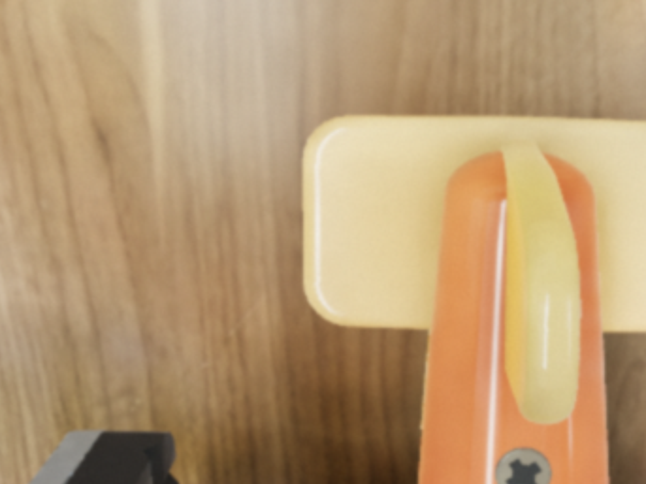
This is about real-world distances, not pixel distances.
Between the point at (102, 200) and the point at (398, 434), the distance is 13.8 cm.
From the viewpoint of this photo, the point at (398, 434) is 35.1 cm away.
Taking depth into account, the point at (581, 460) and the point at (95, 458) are 12.8 cm apart.
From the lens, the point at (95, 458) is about 13.5 cm away.
